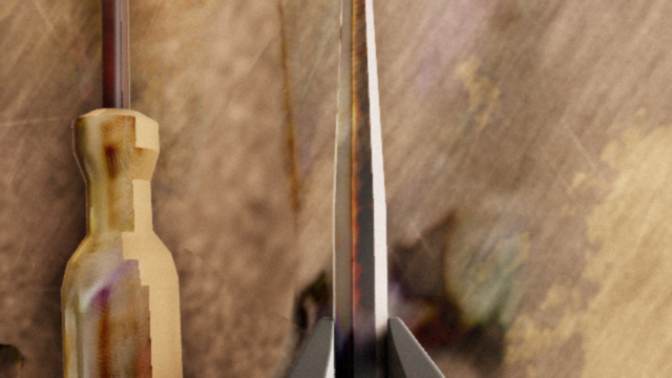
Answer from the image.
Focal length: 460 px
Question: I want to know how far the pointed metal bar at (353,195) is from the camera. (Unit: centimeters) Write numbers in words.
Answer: ten centimetres

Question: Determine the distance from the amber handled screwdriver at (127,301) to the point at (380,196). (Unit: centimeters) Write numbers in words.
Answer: six centimetres

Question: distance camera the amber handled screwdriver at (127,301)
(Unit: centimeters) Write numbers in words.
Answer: eleven centimetres

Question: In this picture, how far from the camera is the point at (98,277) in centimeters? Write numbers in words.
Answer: eleven centimetres

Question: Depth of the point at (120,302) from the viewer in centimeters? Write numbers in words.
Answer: eleven centimetres

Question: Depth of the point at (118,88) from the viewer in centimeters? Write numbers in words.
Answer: twelve centimetres

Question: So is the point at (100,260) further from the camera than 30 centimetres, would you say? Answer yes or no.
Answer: no

